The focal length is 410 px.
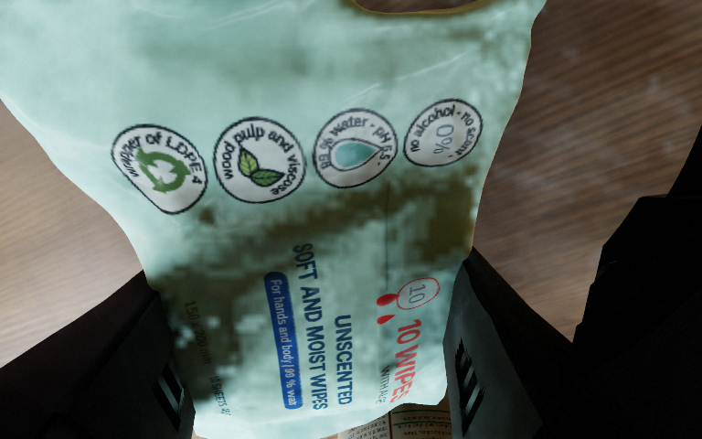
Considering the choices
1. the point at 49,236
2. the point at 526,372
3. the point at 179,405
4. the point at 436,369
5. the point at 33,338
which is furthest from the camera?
the point at 33,338

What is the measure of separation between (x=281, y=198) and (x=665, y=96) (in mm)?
115

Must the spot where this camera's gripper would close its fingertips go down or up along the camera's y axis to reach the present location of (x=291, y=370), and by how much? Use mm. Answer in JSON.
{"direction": "down", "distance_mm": 28}

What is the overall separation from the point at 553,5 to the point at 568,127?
0.035 metres

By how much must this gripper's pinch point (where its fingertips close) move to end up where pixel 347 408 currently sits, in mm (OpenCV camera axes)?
(5, 43, 0)

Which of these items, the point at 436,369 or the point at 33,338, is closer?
the point at 436,369

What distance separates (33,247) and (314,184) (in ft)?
0.443

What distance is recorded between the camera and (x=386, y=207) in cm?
7.7

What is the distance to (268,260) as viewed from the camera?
0.256 ft

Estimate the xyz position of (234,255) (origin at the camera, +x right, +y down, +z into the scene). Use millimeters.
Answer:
(-21, 6, 73)

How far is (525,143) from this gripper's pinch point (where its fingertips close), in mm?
67

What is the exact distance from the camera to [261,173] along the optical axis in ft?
0.208

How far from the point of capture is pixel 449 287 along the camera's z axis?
0.322 ft

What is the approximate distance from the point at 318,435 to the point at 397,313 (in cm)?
5.6

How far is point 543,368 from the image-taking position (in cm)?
6.3

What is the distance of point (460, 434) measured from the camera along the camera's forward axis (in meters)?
0.094

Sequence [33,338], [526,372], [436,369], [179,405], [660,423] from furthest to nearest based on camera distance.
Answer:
[33,338], [436,369], [179,405], [526,372], [660,423]

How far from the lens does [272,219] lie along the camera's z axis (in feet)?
0.225

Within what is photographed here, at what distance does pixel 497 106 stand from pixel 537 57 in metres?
0.053

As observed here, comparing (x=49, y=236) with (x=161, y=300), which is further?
(x=49, y=236)

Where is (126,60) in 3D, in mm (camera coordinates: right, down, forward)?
(-30, -21, 56)

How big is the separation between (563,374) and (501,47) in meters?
0.061

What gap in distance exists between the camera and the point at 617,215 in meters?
0.140

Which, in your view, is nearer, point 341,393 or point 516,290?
point 341,393

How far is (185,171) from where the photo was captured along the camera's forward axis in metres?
0.062

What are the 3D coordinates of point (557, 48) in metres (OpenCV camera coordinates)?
(0.054, -0.044, 0.108)

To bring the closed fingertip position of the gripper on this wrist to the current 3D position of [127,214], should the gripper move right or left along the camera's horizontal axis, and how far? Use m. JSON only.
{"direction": "left", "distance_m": 0.031}
